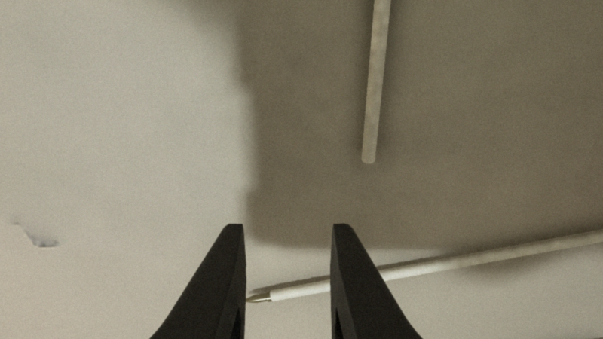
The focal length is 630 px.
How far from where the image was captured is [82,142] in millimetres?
140

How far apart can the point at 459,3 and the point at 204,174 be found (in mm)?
68

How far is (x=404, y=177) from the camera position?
147 millimetres

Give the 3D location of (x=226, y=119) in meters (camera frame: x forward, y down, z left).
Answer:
(0.136, -0.011, 0.016)

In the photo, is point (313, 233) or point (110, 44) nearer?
point (110, 44)

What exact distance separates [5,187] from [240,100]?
6.3 cm

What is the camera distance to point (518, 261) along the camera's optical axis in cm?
16.7

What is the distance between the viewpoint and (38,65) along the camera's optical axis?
0.13 meters

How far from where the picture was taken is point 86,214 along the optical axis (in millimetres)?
155

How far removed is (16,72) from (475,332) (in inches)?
5.63

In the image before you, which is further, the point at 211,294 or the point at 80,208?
the point at 80,208

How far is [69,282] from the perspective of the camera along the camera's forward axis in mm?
172

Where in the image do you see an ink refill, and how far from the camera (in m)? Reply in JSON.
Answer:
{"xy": [381, 29], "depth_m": 0.118}

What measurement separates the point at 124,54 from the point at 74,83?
0.045ft

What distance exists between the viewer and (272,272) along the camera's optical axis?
0.556ft

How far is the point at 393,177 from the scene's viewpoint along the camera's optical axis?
0.483ft

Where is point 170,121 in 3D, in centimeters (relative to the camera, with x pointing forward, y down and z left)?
(13.6, -1.0, 2.9)

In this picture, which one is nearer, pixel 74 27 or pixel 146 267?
pixel 74 27
